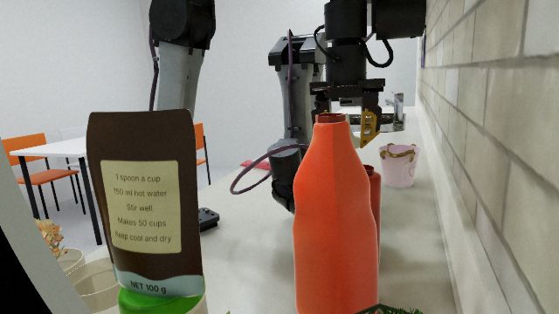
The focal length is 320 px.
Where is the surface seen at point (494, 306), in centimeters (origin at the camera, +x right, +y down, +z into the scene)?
(17.1, 11.9, 25.7)

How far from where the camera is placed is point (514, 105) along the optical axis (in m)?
0.25

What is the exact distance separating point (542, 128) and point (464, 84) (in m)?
0.32

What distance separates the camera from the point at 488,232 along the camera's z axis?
0.32 meters

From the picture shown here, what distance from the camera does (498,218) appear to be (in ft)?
0.94

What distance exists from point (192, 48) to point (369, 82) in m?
0.27

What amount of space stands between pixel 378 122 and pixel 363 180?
0.456 feet

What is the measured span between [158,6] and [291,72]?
243mm

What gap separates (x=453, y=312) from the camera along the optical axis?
0.38 meters

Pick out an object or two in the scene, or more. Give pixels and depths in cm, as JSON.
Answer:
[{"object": "pink bucket", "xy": [394, 170], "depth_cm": 79.3}, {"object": "orange plastic jug", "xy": [347, 255], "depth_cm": 32.3}, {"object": "brown coffee pouch", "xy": [134, 181], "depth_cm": 29.4}, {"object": "chrome tap", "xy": [397, 117], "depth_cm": 181.8}]

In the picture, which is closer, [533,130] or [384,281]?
[533,130]

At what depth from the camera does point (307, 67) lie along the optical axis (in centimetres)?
59.1

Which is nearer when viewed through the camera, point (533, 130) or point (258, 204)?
point (533, 130)

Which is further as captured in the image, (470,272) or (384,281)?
(384,281)

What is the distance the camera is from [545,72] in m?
0.20

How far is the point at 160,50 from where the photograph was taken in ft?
1.63

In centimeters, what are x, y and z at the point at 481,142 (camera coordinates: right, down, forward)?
(22.5, -1.6, 35.9)

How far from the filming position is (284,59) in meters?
0.66
